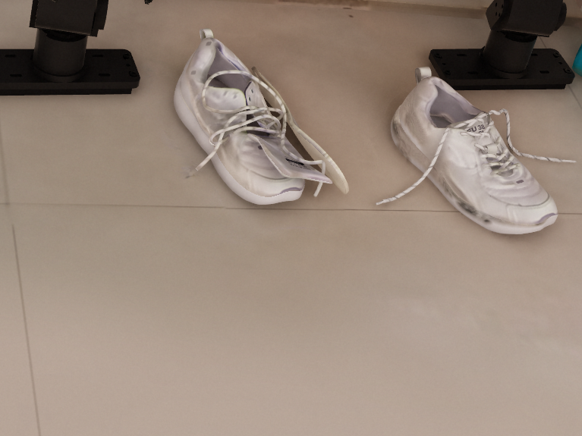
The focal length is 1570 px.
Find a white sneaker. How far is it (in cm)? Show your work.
Pixel: (426, 116)
Opposite edges: (407, 95), (540, 230)
Apparent size = √((540 - 407)² + (230 - 95)²) = 190 px
Physical size ≈ 24.1 cm
Distance = focal length × physical size / apparent size = 1570 × 24.1 / 190 = 199.1 cm
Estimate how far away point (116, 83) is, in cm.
193.6
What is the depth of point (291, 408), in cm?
159.5
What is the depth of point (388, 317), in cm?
173.2
